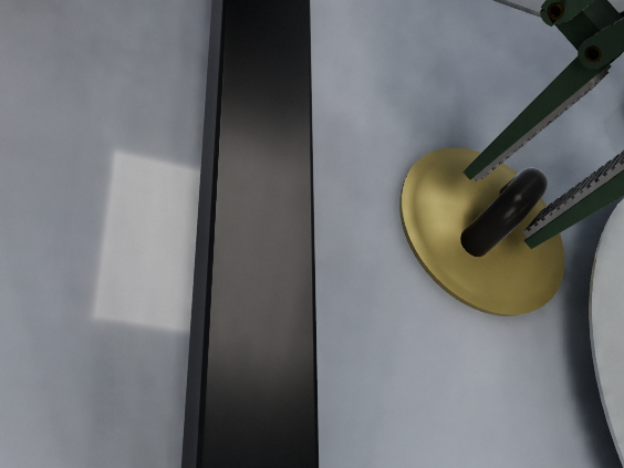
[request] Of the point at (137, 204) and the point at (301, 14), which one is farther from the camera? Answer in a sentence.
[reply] Out of the point at (301, 14) and the point at (137, 204), the one further from the camera is the point at (301, 14).
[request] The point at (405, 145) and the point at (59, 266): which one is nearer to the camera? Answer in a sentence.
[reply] Of the two, the point at (405, 145) and the point at (59, 266), the one nearest the camera is the point at (59, 266).
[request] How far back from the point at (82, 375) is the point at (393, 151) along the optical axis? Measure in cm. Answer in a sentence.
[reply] From the viewpoint, the point at (393, 151) is farther than the point at (82, 375) by approximately 10.7 centimetres.
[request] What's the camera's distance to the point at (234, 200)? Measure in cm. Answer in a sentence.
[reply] The point at (234, 200) appears at a camera distance of 31.0 centimetres.
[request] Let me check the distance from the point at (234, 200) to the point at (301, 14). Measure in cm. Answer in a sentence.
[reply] The actual distance between the point at (234, 200) and the point at (301, 14) is close to 10.7 centimetres.
